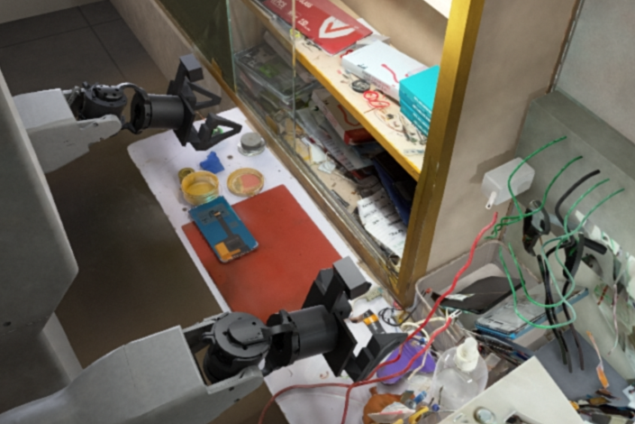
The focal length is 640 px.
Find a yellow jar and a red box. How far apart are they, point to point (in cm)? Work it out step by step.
Yellow jar: pixel (199, 180), depth ≈ 115.8 cm
Red box: pixel (341, 31), depth ≈ 108.4 cm
Gap in the image plane ≈ 36.7 cm
Depth gap = 115.8 - 108.4 = 7.4 cm
Straight-line distance = √(gap in the image plane² + depth gap²) = √(36.7² + 7.4²) = 37.4 cm
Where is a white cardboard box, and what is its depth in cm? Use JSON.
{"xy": [378, 70], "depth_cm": 101.7}
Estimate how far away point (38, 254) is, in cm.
66.9
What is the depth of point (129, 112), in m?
2.325
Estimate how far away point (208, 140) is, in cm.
107.9
